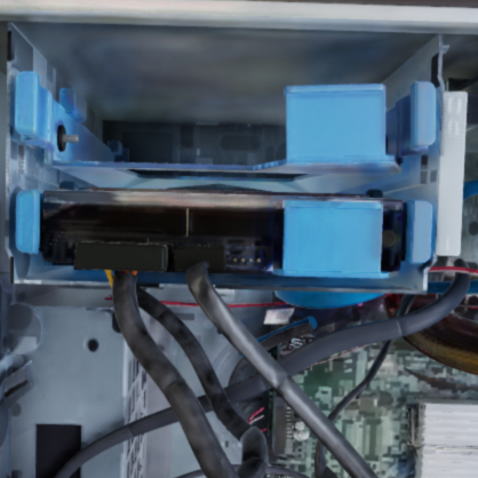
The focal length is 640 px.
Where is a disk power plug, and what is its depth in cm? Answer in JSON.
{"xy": [95, 252], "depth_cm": 16.3}
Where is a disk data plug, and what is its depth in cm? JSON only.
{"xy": [182, 259], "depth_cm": 16.5}
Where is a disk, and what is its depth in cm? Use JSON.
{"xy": [160, 216], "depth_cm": 17.8}
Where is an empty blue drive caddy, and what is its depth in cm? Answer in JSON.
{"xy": [368, 142], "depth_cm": 16.9}
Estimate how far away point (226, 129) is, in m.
0.32
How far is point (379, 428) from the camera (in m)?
0.31
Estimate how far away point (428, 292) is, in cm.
23.9
